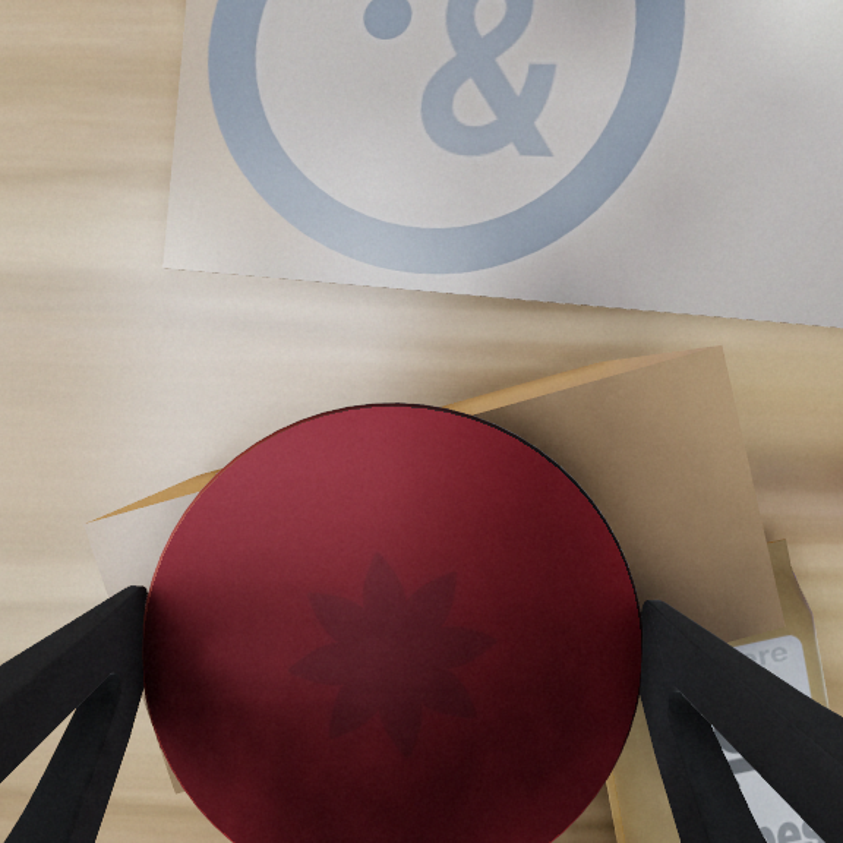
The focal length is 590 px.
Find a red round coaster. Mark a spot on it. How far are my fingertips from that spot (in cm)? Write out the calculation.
Where the fingertips would meet: at (393, 618), depth ≈ 10.9 cm
Red round coaster: at (423, 549), depth ≈ 10.5 cm
Forward = object depth - fingertip depth = 10.5 - 10.9 = -0.4 cm
Right of the fingertips ≈ 0.5 cm
Down from the fingertips ≈ -1.4 cm
Total distance = √(forward² + right² + down²) = √((-0.4)² + 0.5² + (-1.4)²) = 1.5 cm
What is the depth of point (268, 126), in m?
0.21
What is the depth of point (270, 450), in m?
0.10
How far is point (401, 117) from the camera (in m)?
0.21
